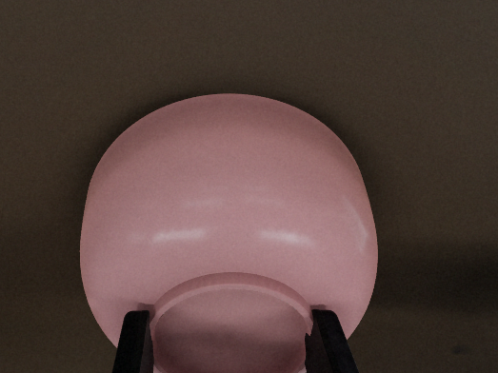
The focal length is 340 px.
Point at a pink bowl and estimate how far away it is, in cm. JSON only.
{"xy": [260, 197], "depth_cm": 8.8}
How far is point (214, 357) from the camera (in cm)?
10.7
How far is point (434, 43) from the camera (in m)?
0.12
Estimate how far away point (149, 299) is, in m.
0.10
